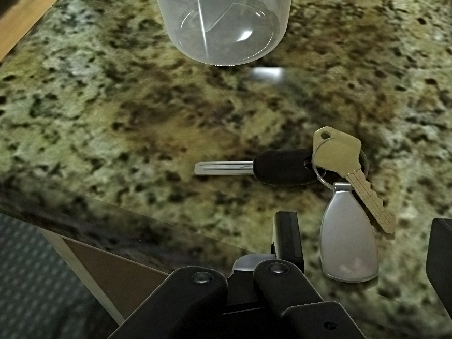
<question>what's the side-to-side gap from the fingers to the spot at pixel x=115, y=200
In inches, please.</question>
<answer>left by 4.0 inches</answer>
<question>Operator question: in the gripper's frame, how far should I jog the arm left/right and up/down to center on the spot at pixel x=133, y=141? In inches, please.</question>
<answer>left by 3.9 inches, up by 0.6 inches</answer>
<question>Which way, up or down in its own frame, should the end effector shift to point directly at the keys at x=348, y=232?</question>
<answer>down</answer>
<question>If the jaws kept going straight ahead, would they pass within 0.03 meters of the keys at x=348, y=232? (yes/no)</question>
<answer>yes</answer>
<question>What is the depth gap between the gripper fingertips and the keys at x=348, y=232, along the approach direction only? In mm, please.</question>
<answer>approximately 38 millimeters</answer>
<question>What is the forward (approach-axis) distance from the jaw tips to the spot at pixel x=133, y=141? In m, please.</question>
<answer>approximately 0.077 meters</answer>
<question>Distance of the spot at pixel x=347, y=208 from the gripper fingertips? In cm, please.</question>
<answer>approximately 4.7 centimeters</answer>
